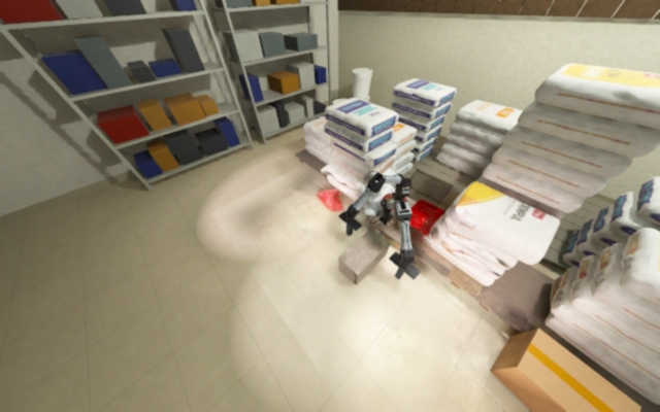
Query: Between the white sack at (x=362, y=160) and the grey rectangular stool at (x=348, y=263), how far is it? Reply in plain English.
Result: Between the grey rectangular stool at (x=348, y=263) and the white sack at (x=362, y=160), the distance is 2.7 feet.
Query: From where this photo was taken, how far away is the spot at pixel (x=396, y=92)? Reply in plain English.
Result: In this image, the depth of the spot at pixel (x=396, y=92) is roughly 6.9 feet.
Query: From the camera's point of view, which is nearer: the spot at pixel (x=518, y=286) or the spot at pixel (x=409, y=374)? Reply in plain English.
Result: Looking at the spot at pixel (x=518, y=286) and the spot at pixel (x=409, y=374), the camera sits closer to the spot at pixel (x=409, y=374).
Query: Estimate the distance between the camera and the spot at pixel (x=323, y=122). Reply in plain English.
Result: The estimated depth of the spot at pixel (x=323, y=122) from the camera is 7.9 feet.
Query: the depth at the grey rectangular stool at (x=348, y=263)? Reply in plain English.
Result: The grey rectangular stool at (x=348, y=263) lies at roughly 4.7 feet from the camera.
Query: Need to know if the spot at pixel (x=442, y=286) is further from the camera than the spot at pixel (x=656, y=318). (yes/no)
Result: Yes.
